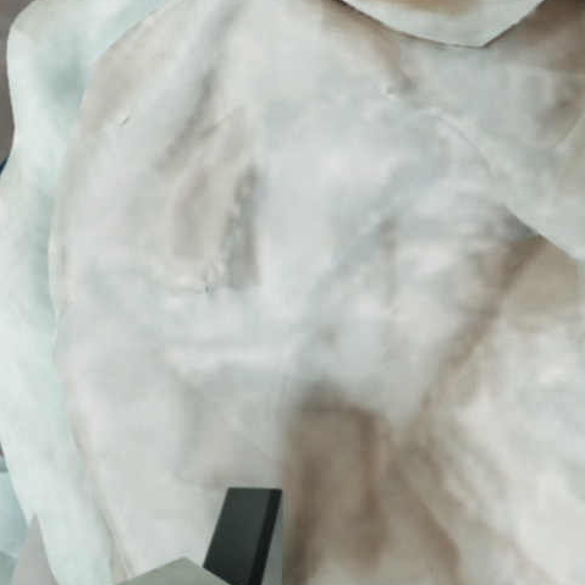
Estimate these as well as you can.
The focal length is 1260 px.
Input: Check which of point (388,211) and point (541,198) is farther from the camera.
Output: Point (388,211).
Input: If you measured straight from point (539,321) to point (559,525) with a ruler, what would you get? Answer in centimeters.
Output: 2.7 cm.
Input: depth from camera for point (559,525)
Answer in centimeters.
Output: 15.6 cm.
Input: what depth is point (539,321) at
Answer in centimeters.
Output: 15.0 cm.
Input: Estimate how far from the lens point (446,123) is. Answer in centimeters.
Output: 14.5 cm.
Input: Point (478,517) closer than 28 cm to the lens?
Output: Yes.
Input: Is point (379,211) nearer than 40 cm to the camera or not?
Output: Yes.
